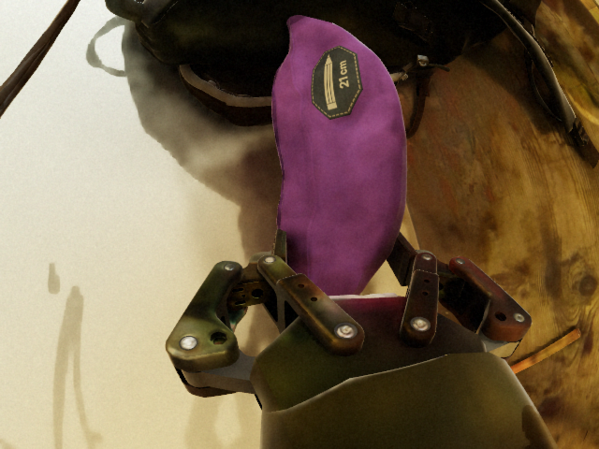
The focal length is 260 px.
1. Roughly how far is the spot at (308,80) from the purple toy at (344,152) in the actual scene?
around 55mm
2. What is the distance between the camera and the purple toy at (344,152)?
around 129mm
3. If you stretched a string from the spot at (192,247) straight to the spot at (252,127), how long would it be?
around 132mm
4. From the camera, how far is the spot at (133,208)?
around 159mm
